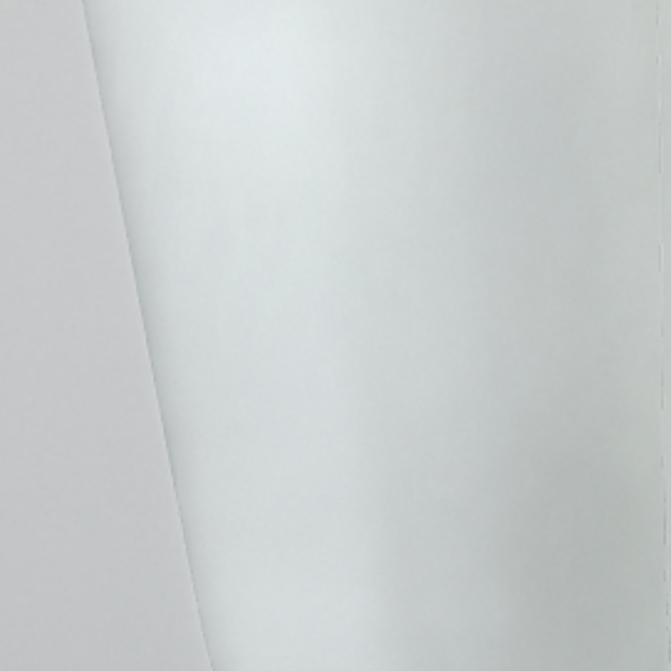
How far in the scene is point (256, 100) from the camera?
0.28 metres

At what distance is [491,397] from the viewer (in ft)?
0.91

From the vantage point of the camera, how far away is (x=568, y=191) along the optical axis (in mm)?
286

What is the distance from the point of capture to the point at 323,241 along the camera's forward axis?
0.28m

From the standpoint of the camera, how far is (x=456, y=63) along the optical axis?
288 mm

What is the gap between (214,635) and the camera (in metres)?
0.27

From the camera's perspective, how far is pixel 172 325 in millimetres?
274

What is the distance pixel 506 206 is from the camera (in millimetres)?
285

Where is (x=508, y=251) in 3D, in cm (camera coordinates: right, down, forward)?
(3.1, -1.5, 28.3)

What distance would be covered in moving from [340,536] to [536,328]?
0.170ft

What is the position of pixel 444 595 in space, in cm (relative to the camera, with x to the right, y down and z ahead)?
(1.9, 4.5, 27.2)

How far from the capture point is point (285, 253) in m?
0.28

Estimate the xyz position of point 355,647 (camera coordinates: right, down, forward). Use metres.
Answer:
(0.003, 0.054, 0.269)
